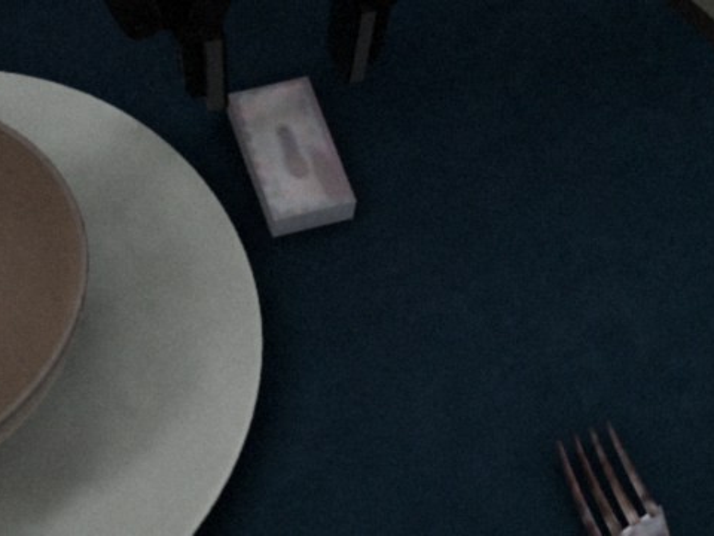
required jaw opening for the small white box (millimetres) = 32
